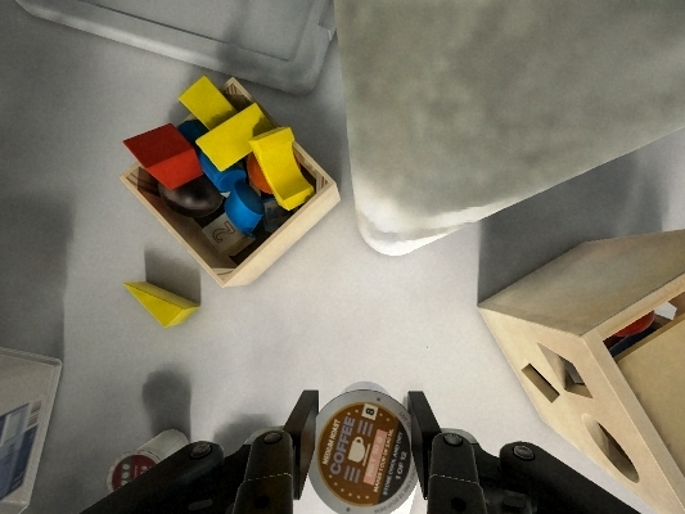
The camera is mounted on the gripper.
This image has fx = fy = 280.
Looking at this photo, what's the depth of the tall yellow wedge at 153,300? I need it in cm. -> approx. 28.2 cm
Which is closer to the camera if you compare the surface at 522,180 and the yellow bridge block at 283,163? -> the surface at 522,180
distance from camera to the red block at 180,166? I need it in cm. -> approx. 24.1 cm
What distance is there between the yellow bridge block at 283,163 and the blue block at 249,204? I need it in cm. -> approx. 4.7 cm
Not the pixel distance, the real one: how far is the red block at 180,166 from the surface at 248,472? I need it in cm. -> approx. 23.7 cm
